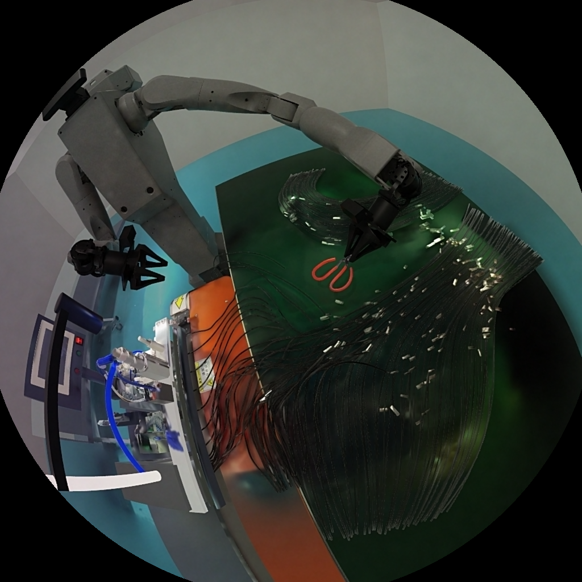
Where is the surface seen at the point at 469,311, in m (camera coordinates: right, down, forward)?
(0.417, 0.048, 0.368)

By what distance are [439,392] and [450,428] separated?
0.084 metres

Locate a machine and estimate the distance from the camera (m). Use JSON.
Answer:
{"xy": [178, 439], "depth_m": 0.302}

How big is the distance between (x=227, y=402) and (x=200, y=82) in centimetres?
85.1

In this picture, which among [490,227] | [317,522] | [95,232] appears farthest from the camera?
[95,232]

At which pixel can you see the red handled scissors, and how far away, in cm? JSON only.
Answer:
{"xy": [347, 260], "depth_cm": 45.7}

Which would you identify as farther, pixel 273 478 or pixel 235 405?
pixel 235 405

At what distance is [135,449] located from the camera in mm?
468

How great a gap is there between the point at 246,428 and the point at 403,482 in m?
0.337

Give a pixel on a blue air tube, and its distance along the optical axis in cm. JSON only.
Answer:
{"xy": [112, 370], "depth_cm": 29.7}

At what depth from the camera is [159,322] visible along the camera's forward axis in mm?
454

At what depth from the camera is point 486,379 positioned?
0.287 m

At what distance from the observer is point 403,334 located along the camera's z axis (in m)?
0.389

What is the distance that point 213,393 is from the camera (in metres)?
0.421

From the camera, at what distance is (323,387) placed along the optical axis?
37.8 cm

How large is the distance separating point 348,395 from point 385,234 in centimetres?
31.1

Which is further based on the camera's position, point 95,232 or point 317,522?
point 95,232

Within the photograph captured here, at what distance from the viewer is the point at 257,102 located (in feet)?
1.513

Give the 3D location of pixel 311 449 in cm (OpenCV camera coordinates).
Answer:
(3.9, 29.8, 31.8)

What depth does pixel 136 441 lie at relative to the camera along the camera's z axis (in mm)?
484
